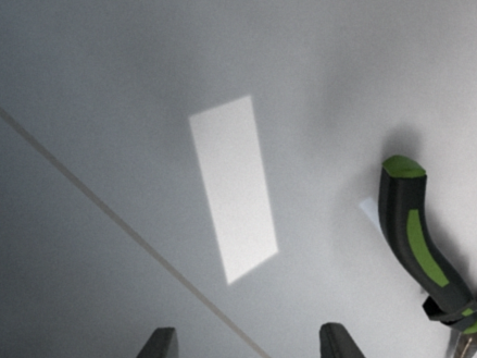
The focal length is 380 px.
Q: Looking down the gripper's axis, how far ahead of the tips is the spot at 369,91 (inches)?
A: 2.2
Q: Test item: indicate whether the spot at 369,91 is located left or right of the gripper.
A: right
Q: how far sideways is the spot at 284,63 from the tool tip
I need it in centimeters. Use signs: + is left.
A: -1.2
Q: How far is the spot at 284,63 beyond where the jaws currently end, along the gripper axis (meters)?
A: 0.057
